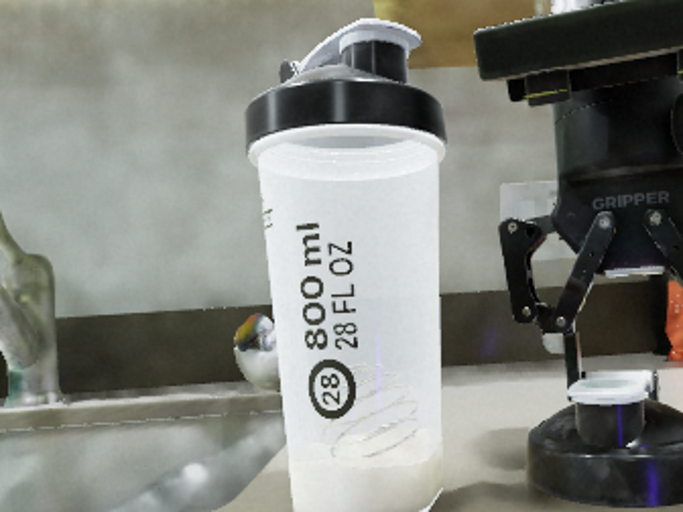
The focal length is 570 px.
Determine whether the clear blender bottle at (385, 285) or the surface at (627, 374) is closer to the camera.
clear blender bottle at (385, 285)

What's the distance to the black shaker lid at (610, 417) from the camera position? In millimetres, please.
231

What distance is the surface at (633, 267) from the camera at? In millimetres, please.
274

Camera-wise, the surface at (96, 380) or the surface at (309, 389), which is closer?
surface at (309, 389)

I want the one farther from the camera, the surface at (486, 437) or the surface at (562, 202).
surface at (486, 437)

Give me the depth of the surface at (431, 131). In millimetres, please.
251

